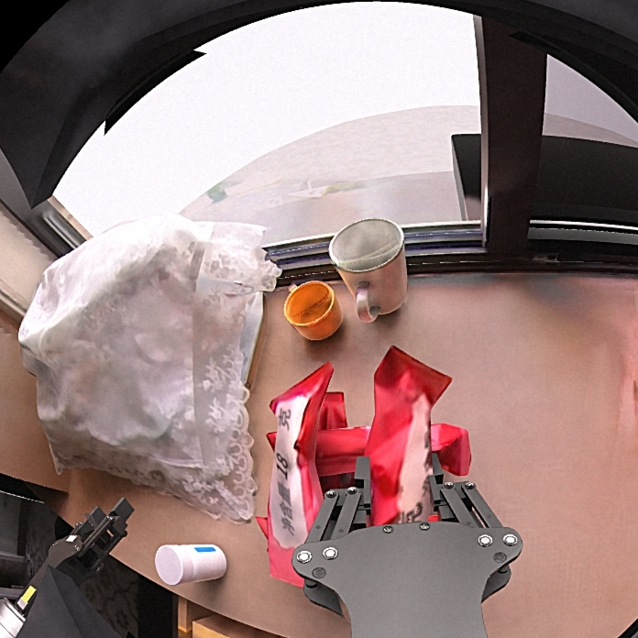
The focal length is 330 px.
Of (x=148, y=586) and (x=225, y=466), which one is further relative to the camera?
(x=148, y=586)

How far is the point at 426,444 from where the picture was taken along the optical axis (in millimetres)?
150

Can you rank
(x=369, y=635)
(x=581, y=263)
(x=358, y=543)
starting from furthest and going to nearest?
1. (x=581, y=263)
2. (x=358, y=543)
3. (x=369, y=635)

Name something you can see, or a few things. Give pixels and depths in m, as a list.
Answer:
- orange cup (313, 311): 0.460 m
- white bottle (206, 561): 0.285 m
- red snack packet (300, 496): 0.212 m
- white lace-edged cover (131, 369): 0.360 m
- mug (363, 265): 0.428 m

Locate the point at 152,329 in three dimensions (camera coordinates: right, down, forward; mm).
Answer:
(-197, 7, 352)

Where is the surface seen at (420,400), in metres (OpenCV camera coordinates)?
(0.053, 0.043, 0.162)

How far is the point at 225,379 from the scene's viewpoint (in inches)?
15.64

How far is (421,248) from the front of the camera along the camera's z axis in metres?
0.44

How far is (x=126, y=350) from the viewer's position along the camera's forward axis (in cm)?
35.3

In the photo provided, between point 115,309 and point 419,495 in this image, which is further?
point 115,309

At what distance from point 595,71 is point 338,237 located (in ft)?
1.26

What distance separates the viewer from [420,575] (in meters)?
0.08

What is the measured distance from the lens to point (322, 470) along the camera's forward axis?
10.08 inches

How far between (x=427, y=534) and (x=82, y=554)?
10.16 inches

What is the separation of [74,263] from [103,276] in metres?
0.17

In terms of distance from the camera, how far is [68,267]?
422 mm

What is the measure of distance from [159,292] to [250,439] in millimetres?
206

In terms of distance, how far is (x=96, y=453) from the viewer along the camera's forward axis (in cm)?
37.7
